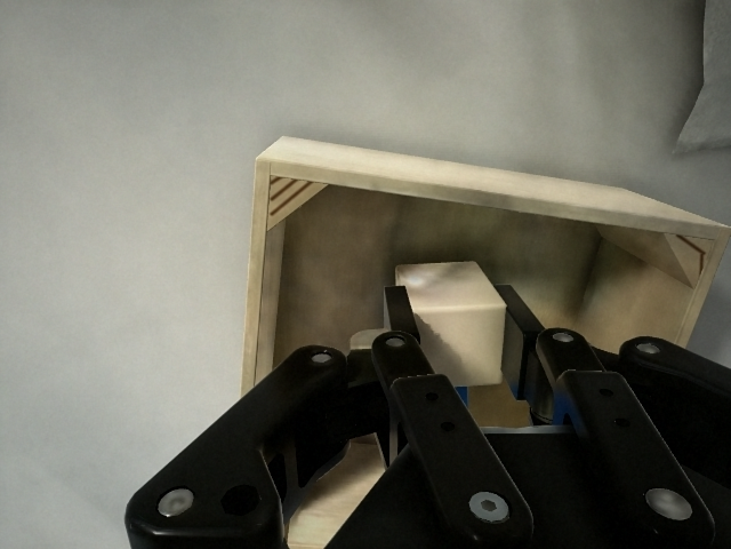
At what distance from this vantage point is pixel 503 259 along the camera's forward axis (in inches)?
7.92

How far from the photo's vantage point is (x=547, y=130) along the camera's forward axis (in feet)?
0.620

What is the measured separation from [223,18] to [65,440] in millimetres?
189

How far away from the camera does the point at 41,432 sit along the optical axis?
0.737ft

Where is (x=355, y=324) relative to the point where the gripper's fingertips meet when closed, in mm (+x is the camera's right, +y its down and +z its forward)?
(-31, 7, 35)

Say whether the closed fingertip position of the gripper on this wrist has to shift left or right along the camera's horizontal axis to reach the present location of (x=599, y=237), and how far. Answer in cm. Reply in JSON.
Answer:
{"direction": "right", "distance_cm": 6.4}

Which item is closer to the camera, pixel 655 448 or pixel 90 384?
pixel 655 448

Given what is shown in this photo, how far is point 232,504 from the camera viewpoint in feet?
0.267

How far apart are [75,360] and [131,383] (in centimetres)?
2.4

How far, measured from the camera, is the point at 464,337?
153 millimetres

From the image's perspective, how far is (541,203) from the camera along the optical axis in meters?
0.136

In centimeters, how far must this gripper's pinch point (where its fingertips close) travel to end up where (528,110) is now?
8.1

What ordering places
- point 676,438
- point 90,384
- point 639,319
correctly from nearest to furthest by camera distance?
point 676,438 < point 639,319 < point 90,384

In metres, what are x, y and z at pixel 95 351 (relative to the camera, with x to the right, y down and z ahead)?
(-0.112, 0.032, 0.212)

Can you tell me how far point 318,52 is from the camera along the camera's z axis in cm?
17.7

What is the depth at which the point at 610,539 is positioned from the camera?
0.243 ft

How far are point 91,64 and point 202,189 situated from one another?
0.054 metres

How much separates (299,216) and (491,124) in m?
0.079

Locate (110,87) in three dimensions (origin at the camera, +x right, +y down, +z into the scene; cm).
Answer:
(-8.9, -6.5, 17.8)

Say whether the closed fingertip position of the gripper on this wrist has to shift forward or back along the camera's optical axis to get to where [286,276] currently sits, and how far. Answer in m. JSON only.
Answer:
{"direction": "forward", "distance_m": 0.027}

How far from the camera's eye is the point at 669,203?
0.200m

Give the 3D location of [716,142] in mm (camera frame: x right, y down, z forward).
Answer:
(132, -50, 191)

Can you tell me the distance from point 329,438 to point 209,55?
5.29 inches

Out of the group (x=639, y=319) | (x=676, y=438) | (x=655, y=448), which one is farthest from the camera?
(x=639, y=319)

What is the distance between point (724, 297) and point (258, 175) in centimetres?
20.2

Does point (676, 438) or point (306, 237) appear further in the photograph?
point (306, 237)
